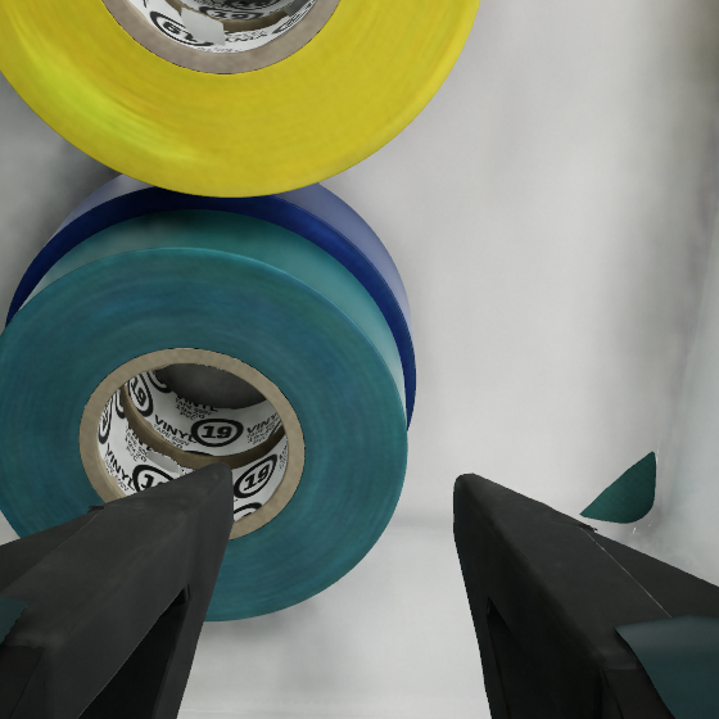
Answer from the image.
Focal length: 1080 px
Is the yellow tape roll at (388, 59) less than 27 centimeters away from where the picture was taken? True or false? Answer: True.
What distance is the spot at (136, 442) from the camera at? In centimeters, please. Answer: Around 20.1 centimeters.
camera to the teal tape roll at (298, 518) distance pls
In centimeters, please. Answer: Around 18.8 centimeters.
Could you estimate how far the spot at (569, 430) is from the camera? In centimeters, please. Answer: Around 22.4 centimeters.
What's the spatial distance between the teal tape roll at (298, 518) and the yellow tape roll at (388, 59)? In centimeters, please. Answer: Around 8.0 centimeters.
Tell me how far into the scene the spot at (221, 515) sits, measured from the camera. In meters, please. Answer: Around 0.159 meters.
